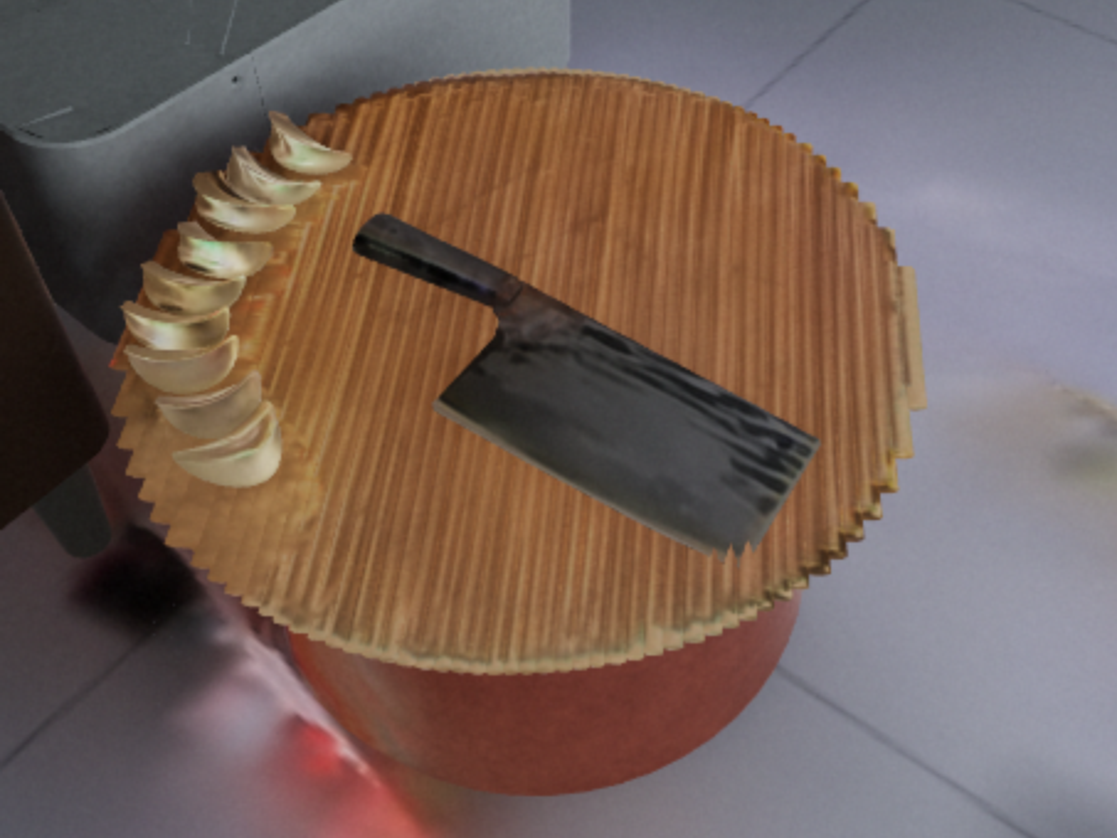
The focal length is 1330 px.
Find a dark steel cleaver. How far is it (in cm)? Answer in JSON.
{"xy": [689, 489], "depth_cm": 67.8}
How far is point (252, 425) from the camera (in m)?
0.674
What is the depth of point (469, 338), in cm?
74.4
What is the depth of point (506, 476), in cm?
68.4
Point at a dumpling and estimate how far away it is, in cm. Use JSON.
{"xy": [213, 363], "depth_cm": 70.6}
